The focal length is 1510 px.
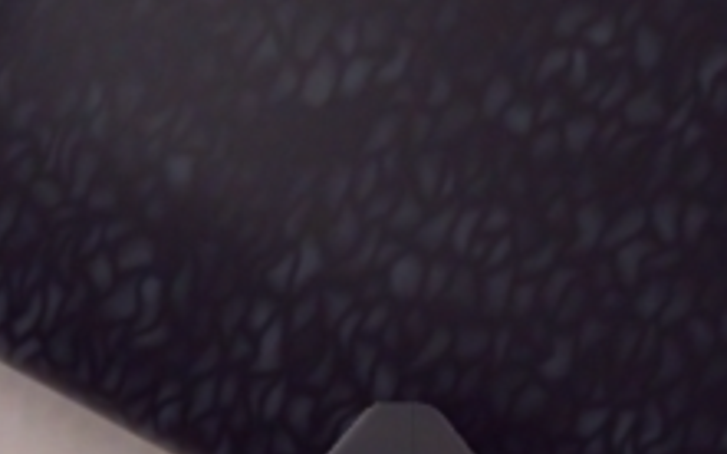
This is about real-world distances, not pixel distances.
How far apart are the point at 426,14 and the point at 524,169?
12 millimetres

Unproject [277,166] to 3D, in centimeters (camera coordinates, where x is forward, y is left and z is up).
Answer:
(9.8, 0.6, 0.4)

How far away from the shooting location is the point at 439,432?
0.284ft

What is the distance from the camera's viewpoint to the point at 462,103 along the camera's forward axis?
97mm

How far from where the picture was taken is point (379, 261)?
0.319 ft

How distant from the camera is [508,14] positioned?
0.096 meters

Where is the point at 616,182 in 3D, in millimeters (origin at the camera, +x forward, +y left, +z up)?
(96, -16, 3)

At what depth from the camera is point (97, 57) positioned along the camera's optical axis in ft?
0.323

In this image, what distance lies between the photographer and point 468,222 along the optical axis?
97 mm

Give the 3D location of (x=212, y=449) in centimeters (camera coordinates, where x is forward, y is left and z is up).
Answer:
(10.1, 1.0, -1.5)

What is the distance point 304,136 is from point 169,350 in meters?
0.017

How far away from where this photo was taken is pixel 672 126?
0.313ft

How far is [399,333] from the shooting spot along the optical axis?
9.8cm

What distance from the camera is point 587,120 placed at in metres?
0.096
